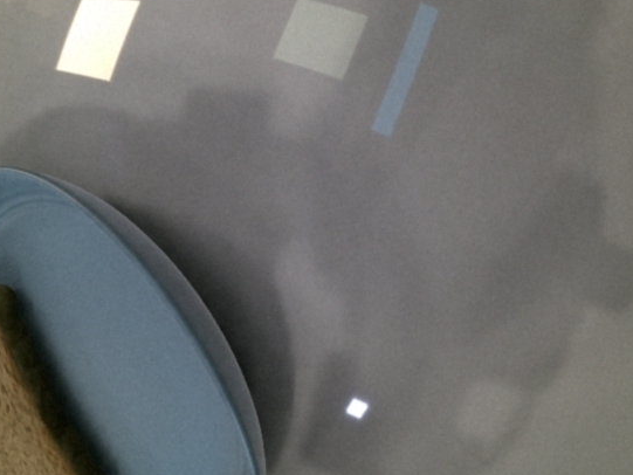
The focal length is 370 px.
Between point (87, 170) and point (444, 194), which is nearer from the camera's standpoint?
point (444, 194)

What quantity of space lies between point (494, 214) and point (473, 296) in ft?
0.08

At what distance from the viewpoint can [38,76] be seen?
12.2 centimetres

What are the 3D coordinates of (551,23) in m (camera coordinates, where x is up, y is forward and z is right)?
(0.067, 0.088, 0.075)

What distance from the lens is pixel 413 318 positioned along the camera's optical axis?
4.31 inches

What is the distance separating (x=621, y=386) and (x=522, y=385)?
45mm

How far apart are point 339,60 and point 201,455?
151 mm

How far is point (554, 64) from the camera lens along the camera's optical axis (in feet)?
0.30

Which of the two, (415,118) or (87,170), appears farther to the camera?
(87,170)

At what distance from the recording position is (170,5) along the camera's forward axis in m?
0.11

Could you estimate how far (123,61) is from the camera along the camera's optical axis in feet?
0.37

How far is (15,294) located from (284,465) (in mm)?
145

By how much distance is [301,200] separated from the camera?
0.11m

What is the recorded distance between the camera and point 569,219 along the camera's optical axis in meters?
0.10

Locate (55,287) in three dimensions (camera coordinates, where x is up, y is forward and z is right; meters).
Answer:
(-0.019, 0.128, -0.109)

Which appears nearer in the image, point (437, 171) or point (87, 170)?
point (437, 171)

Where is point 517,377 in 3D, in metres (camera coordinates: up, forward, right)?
(-0.044, 0.105, 0.068)

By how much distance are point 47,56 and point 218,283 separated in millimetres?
128

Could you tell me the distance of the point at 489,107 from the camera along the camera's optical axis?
0.10m

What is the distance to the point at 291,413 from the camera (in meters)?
0.12
